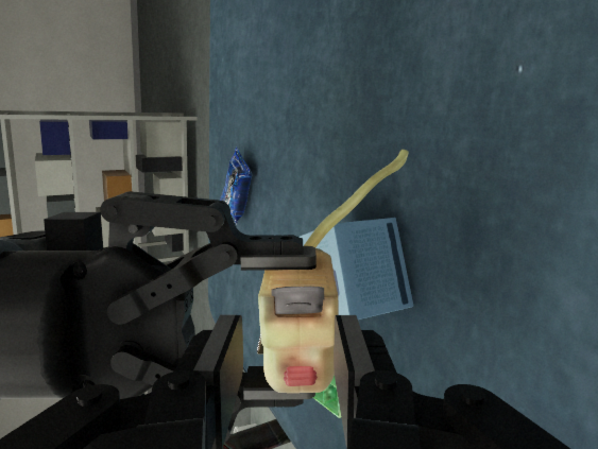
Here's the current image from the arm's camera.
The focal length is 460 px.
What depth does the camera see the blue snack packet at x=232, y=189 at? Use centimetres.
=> 75.4
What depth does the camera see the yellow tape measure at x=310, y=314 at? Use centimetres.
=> 19.7
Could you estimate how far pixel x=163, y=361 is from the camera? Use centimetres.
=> 23.7
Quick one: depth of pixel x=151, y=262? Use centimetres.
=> 24.4
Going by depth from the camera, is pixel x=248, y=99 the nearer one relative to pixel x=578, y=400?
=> no
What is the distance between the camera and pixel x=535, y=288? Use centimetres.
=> 31.4
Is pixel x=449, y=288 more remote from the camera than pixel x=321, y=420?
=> no
